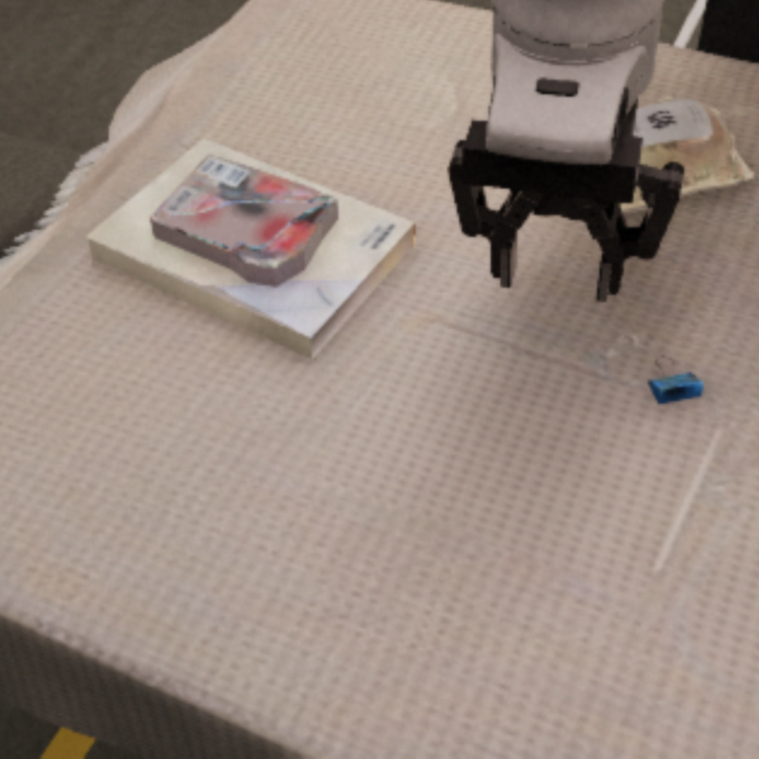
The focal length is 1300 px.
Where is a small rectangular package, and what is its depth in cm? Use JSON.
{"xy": [242, 213], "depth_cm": 97.4}
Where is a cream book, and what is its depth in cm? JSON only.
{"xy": [315, 300], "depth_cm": 93.9}
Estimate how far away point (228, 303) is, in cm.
95.2
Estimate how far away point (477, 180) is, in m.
0.708
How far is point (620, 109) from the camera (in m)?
0.663
